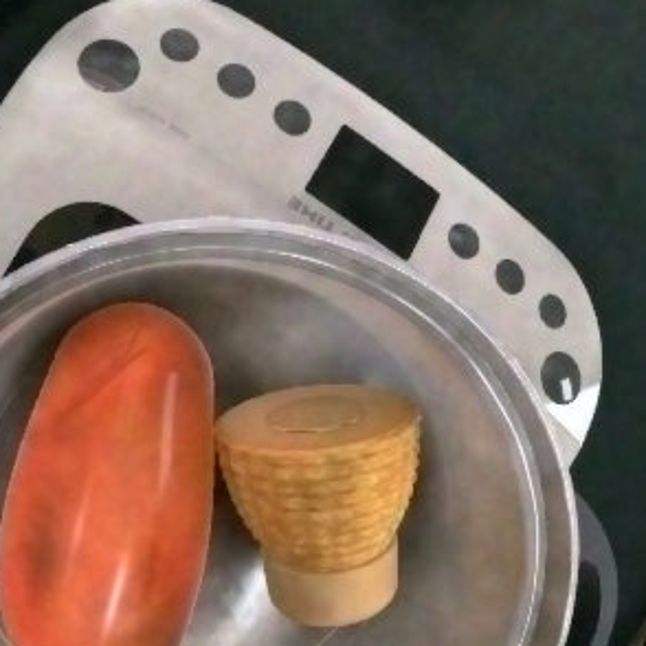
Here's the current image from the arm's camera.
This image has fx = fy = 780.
How long is it, the toy located at (275, 460) in mm? Just the number.
46
How wide is the toy located at (275, 460), so I know how far to open the claw in mm? Just the number.
30
How long would a straight line from the toy located at (275, 460) to the orange toy carrot located at (124, 451) be in mm? Just the number.
24
